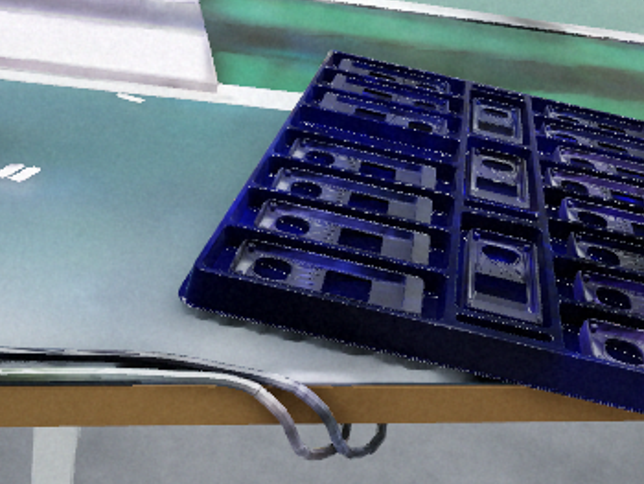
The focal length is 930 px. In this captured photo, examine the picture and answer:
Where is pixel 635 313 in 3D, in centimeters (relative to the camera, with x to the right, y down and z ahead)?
(17.6, 4.0, 52.5)

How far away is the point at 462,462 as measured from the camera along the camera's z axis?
1.54 meters

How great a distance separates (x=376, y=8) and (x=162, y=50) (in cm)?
41.0

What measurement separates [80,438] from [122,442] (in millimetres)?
64

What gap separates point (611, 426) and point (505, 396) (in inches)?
51.96

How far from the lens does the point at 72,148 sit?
63.6cm

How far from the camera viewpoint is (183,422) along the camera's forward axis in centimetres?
44.6

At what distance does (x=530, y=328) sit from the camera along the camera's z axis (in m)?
0.48

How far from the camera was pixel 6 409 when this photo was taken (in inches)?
16.49

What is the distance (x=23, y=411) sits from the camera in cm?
42.1

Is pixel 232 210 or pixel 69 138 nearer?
pixel 232 210

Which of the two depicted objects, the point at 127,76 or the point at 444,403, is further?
the point at 127,76

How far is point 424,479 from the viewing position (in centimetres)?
148.7

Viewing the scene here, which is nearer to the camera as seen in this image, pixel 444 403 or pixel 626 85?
pixel 444 403

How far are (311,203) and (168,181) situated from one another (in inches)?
4.19

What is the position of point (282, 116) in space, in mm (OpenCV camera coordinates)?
(-32, -102, 759)

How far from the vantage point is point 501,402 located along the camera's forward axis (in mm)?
487
